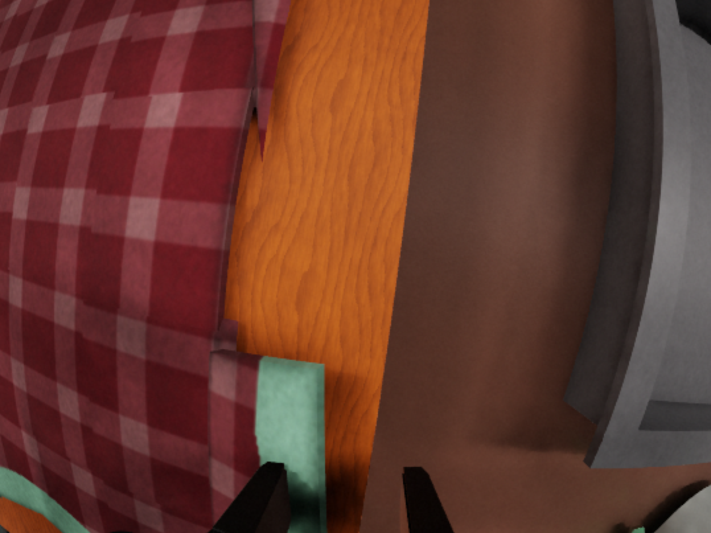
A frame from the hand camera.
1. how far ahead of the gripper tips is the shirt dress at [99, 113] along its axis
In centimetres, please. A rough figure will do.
1
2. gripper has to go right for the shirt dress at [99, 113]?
No
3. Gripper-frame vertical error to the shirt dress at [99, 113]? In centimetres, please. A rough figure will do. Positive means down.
-13
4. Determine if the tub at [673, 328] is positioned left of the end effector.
No
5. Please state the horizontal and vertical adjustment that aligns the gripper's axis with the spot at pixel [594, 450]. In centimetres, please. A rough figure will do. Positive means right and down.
(11, 2)
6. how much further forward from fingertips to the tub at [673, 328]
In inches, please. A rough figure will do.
4
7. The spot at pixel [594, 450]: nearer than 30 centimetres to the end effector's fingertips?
Yes
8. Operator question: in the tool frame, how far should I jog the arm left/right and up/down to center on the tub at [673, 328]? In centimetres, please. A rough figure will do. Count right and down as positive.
(22, -2)
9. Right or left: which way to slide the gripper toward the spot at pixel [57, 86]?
left
